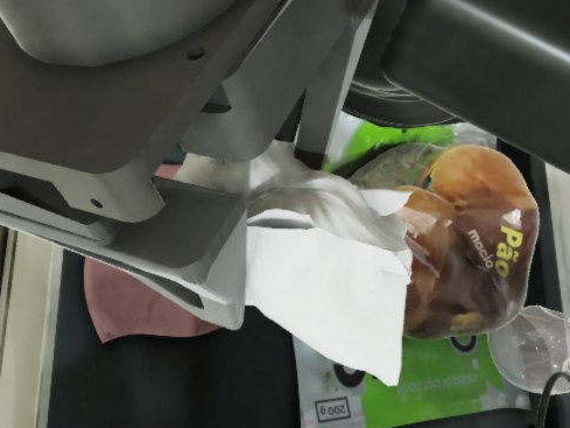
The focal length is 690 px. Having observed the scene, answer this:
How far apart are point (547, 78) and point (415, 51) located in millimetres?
19

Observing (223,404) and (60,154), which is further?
(223,404)

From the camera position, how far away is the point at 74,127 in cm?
12.1

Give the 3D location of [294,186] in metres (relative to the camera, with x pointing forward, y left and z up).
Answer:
(0.194, -0.003, 0.008)

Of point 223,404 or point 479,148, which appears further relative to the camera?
point 479,148

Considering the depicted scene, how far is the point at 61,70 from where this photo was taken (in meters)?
0.134

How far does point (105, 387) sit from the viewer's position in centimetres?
42.0

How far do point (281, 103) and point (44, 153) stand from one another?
0.172 feet

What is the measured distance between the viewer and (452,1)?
0.302ft

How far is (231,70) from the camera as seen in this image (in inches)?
5.12

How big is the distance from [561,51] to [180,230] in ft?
0.262

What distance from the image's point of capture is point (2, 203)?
15.1cm

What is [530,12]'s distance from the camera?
0.300 feet

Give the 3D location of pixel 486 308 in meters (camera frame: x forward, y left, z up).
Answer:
(0.511, -0.151, -0.070)

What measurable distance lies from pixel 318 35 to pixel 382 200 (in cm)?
6.7

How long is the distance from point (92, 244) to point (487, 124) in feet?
0.272

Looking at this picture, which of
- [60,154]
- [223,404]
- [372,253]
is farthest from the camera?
[223,404]

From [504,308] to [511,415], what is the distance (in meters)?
0.119

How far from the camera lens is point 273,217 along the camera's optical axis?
18.0 centimetres

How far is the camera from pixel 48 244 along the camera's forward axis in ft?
1.766

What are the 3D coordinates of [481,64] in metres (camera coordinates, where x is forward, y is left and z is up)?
(0.097, -0.028, 0.021)

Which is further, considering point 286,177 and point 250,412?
point 250,412

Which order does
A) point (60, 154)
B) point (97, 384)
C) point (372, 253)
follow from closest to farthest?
point (60, 154) → point (372, 253) → point (97, 384)
